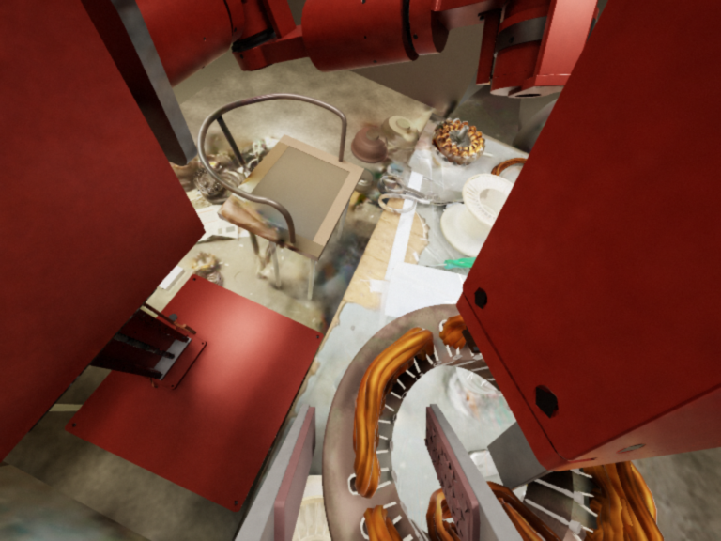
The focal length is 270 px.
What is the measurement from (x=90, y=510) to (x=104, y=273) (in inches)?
49.18

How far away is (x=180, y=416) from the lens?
84.5cm

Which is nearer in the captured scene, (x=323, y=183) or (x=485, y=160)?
(x=485, y=160)

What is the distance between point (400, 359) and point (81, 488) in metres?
1.447

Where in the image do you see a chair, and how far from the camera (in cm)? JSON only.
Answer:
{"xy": [285, 192], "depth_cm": 97.7}

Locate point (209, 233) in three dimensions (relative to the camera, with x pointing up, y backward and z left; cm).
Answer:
(19.1, -139.1, 77.6)

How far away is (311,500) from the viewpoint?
0.262 meters

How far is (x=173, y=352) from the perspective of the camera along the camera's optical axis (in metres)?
0.870

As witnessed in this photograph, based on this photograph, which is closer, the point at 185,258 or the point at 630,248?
the point at 630,248

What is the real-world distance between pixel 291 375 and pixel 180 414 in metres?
0.347

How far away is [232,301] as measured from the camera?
1.030 meters

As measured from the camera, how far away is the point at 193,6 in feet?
0.783

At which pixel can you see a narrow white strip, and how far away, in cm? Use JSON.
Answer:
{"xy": [396, 247], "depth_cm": 52.7}

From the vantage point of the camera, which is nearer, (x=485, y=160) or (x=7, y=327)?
(x=7, y=327)

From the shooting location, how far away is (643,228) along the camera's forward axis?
0.035 meters

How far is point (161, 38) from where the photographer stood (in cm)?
22.2

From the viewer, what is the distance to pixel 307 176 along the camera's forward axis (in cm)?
103.0

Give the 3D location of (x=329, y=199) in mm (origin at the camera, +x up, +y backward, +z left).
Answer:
(264, -1006, 114)

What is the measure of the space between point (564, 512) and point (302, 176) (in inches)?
41.98
